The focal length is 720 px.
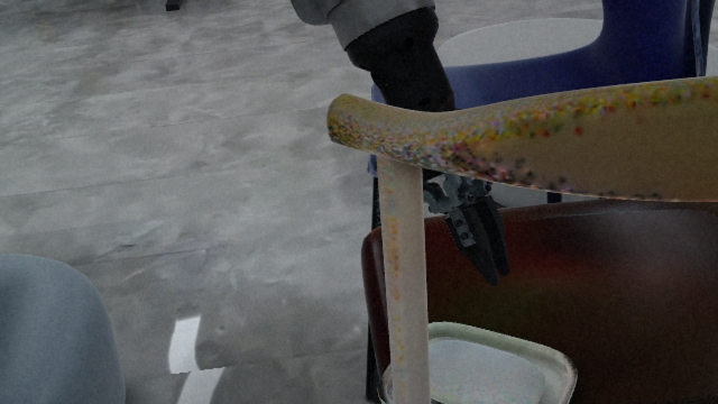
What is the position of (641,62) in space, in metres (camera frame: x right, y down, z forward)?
(0.377, -0.187, 0.958)

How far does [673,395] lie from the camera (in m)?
0.498

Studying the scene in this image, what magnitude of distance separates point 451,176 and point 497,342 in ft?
0.484

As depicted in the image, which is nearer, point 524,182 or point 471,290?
point 524,182

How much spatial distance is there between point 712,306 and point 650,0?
21.56 inches

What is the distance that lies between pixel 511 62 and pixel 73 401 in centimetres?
82.6

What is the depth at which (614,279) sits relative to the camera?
62.1 cm

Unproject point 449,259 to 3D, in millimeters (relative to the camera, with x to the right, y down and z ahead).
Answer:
(85, 54, 672)

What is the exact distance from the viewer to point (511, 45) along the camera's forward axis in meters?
1.833

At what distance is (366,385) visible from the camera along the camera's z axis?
1114 mm

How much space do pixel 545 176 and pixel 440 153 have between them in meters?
0.048

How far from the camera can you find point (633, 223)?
2.287 feet

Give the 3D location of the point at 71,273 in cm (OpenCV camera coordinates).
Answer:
(-42.4, 10.5, 105.5)

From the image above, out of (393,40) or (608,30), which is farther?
(608,30)

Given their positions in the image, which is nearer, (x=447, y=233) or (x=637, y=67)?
(x=447, y=233)

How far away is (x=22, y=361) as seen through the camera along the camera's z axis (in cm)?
85.8

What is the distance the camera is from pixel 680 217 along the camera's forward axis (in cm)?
70.0

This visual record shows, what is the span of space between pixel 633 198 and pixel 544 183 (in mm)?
39

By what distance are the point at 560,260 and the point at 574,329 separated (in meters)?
0.098

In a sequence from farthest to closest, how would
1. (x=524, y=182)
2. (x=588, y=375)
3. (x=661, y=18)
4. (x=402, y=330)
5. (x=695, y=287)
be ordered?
(x=661, y=18) > (x=695, y=287) > (x=588, y=375) > (x=402, y=330) > (x=524, y=182)

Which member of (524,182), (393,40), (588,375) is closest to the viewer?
(524,182)

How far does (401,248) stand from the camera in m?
0.374

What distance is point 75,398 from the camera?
0.861 metres
